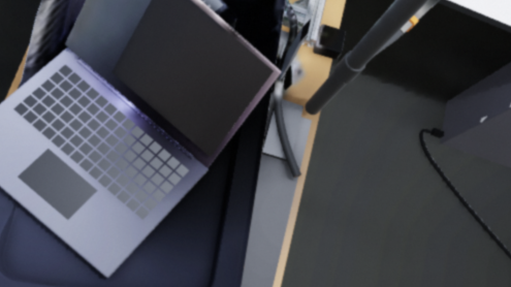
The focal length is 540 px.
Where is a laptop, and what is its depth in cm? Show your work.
Location: (112, 140)
Edges: (31, 212), (207, 5)
Size in the image = √((207 − 31)² + (212 − 5)²) = 272 px
True size ≈ 40.4 cm
Distance = focal length × true size ÷ size in the image = 540 × 40.4 ÷ 272 = 80.2 cm
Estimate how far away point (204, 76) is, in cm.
81.6
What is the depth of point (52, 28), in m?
0.895
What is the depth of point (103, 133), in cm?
86.1
